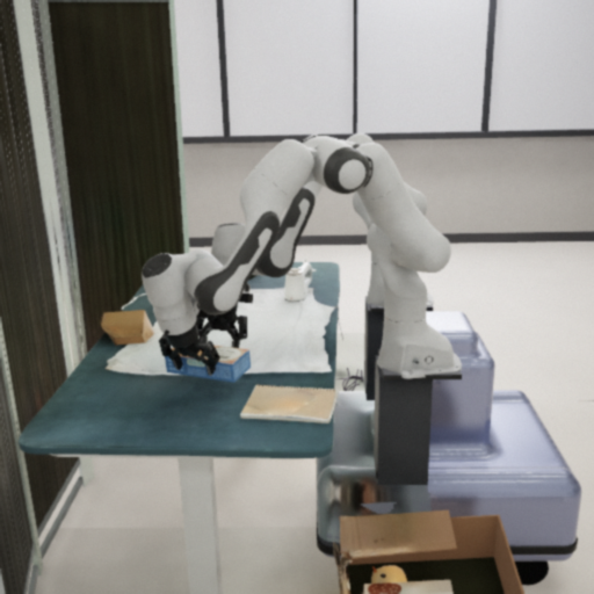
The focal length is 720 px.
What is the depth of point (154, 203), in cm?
311.1
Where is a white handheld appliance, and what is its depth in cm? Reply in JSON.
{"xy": [292, 280], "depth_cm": 242.4}
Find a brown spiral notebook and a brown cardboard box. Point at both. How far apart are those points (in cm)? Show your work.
Brown spiral notebook: pixel (287, 405), depth ≈ 173.3 cm
Brown cardboard box: pixel (137, 326), depth ≈ 214.8 cm
Offset across the image ≈ 48.6 cm
Depth offset = 214.8 - 173.3 = 41.5 cm
Total distance = sqrt(offset across the image^2 + depth offset^2) = sqrt(48.6^2 + 41.5^2) = 63.9 cm
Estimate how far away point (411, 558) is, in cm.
191.8
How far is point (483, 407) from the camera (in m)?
2.130
